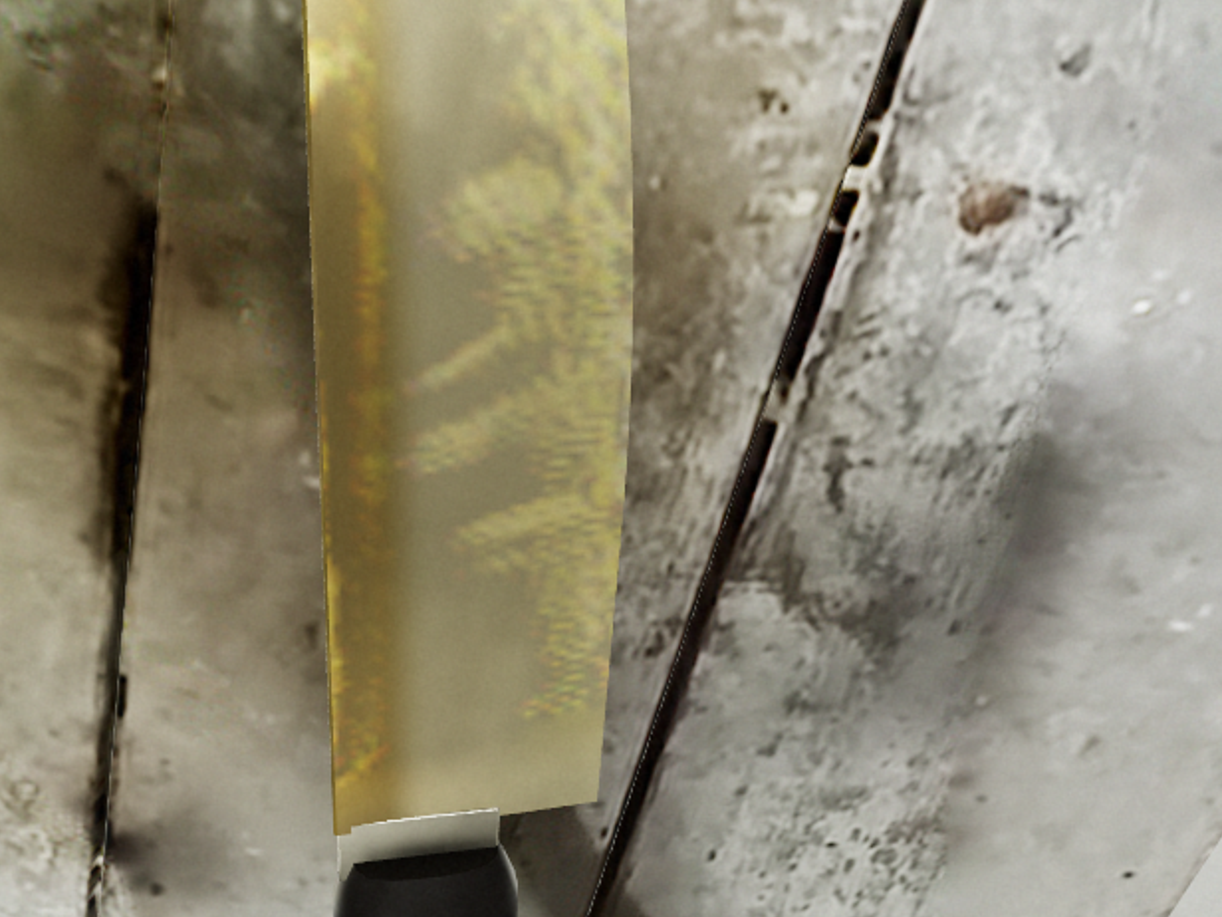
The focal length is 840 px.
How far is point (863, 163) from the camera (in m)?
0.109
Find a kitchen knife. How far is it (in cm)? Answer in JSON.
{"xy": [463, 413], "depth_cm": 5.8}
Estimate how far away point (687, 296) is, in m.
0.113
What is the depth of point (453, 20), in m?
0.049
